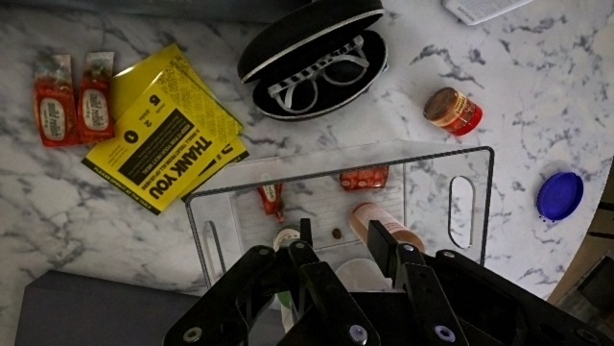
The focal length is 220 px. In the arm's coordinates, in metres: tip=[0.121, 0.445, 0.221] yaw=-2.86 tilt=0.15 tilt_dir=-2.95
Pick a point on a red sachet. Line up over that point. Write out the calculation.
Red sachet: pixel (102, 130)
Where the gripper would land: (306, 182)
Gap right in the image ≈ -0.226 m
Gap up in the image ≈ 0.059 m
Image right, in the arm's axes = (cos(yaw), sin(yaw)) = (cos(-2.86), sin(-2.86)) = (-0.961, -0.278)
Image up, in the arm's axes = (-sin(yaw), cos(yaw)) = (0.278, -0.961)
Move = gap right * image right + gap up * image up = -0.226 * (-0.961, -0.278) + 0.059 * (0.278, -0.961) = (0.234, 0.006) m
New position = tip + move = (0.121, 0.445) + (0.234, 0.006) = (0.355, 0.451) m
Distance to move = sqrt(0.234^2 + 0.006^2) = 0.234 m
Lined up to begin with (within 0.02 m)? 0.234 >= 0.02, so no
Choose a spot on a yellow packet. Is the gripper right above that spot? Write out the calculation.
Yellow packet: pixel (121, 90)
Where the gripper would land: (306, 182)
Gap right in the image ≈ -0.207 m
Gap up in the image ≈ 0.102 m
Image right, in the arm's axes = (cos(yaw), sin(yaw)) = (cos(-2.86), sin(-2.86)) = (-0.961, -0.278)
Image up, in the arm's axes = (-sin(yaw), cos(yaw)) = (0.278, -0.961)
Move = gap right * image right + gap up * image up = -0.207 * (-0.961, -0.278) + 0.102 * (0.278, -0.961) = (0.227, -0.040) m
New position = tip + move = (0.121, 0.445) + (0.227, -0.040) = (0.348, 0.405) m
Distance to move = sqrt(0.227^2 + (-0.040)^2) = 0.230 m
Lined up (within 0.02 m)? 0.230 >= 0.02, so no
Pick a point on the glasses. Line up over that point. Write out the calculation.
Glasses: pixel (297, 89)
Where the gripper would land: (306, 182)
Gap right in the image ≈ -0.017 m
Gap up in the image ≈ 0.114 m
Image right, in the arm's axes = (cos(yaw), sin(yaw)) = (cos(-2.86), sin(-2.86)) = (-0.961, -0.278)
Image up, in the arm's axes = (-sin(yaw), cos(yaw)) = (0.278, -0.961)
Move = gap right * image right + gap up * image up = -0.017 * (-0.961, -0.278) + 0.114 * (0.278, -0.961) = (0.048, -0.105) m
New position = tip + move = (0.121, 0.445) + (0.048, -0.105) = (0.169, 0.340) m
Distance to move = sqrt(0.048^2 + (-0.105)^2) = 0.115 m
Lined up to begin with (within 0.02 m)? 0.115 >= 0.02, so no
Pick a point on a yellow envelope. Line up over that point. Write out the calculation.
Yellow envelope: pixel (174, 113)
Where the gripper would land: (306, 182)
Gap right in the image ≈ -0.156 m
Gap up in the image ≈ 0.080 m
Image right, in the arm's axes = (cos(yaw), sin(yaw)) = (cos(-2.86), sin(-2.86)) = (-0.961, -0.278)
Image up, in the arm's axes = (-sin(yaw), cos(yaw)) = (0.278, -0.961)
Move = gap right * image right + gap up * image up = -0.156 * (-0.961, -0.278) + 0.080 * (0.278, -0.961) = (0.172, -0.034) m
New position = tip + move = (0.121, 0.445) + (0.172, -0.034) = (0.293, 0.411) m
Distance to move = sqrt(0.172^2 + (-0.034)^2) = 0.175 m
Lined up to begin with (within 0.02 m)? 0.175 >= 0.02, so no
